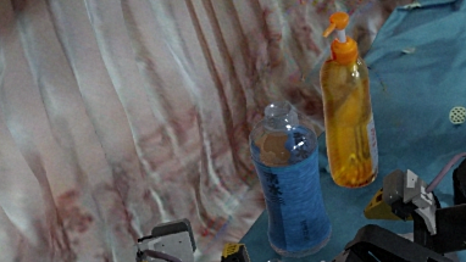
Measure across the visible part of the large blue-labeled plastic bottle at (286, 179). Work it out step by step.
True size ≈ 7.9 cm
Edges: (261, 183), (319, 174)
Size in pixels = √((319 - 261)² + (183 - 174)²) = 59 px
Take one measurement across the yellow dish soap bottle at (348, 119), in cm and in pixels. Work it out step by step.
True size ≈ 6.9 cm
Edges: (324, 122), (373, 117)
Size in pixels = √((373 - 324)² + (122 - 117)²) = 49 px
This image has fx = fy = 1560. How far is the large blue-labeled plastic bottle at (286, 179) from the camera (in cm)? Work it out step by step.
Depth = focal length · true size / size in pixels = 1560 · 7.9 / 59 = 208.9 cm
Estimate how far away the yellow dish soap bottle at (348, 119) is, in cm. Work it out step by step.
Depth = focal length · true size / size in pixels = 1560 · 6.9 / 49 = 219.7 cm
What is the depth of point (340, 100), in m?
2.147
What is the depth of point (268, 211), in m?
2.115
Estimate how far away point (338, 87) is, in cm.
213.7
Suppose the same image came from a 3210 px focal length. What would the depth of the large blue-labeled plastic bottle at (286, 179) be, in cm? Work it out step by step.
Depth = focal length · true size / size in pixels = 3210 · 7.9 / 59 = 429.8 cm
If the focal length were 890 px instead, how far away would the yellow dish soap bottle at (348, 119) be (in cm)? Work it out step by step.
Depth = focal length · true size / size in pixels = 890 · 6.9 / 49 = 125.3 cm
